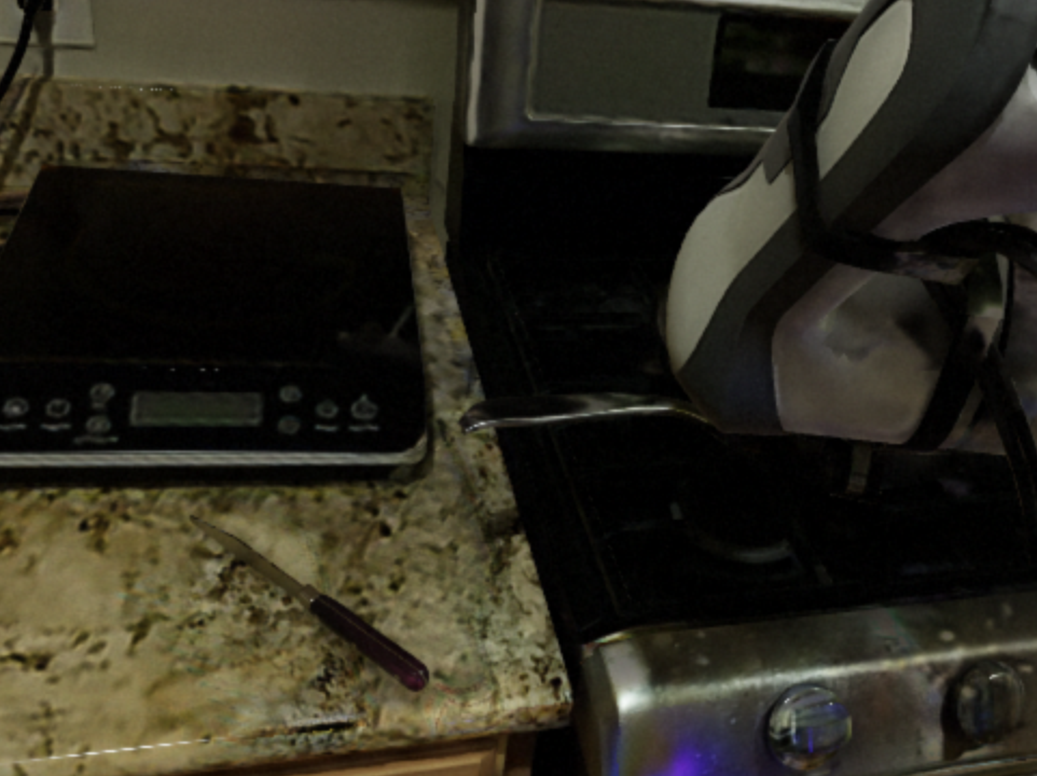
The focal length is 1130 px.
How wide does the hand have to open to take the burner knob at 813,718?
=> 5.0 cm
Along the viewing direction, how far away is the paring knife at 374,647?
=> 63.2 cm
